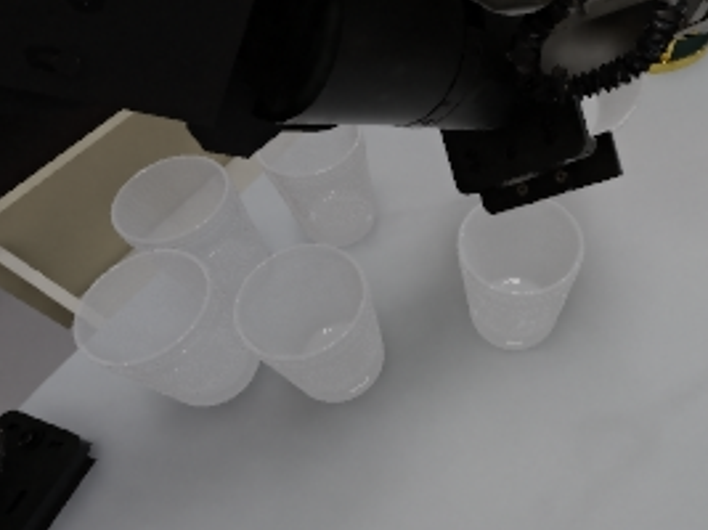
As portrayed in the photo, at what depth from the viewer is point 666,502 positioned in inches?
10.82

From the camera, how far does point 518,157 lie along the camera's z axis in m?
0.195

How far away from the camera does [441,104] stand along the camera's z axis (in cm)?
15.5

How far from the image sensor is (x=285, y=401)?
38.2cm

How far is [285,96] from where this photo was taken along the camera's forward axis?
0.436 ft

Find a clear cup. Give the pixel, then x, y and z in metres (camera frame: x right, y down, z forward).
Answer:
[197,359], at (-0.079, 0.055, 0.331)

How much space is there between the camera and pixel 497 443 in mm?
323

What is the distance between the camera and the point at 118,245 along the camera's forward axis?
2.326 ft

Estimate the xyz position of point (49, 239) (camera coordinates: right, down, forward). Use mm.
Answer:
(-303, -31, 643)

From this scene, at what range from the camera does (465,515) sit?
1.008 feet
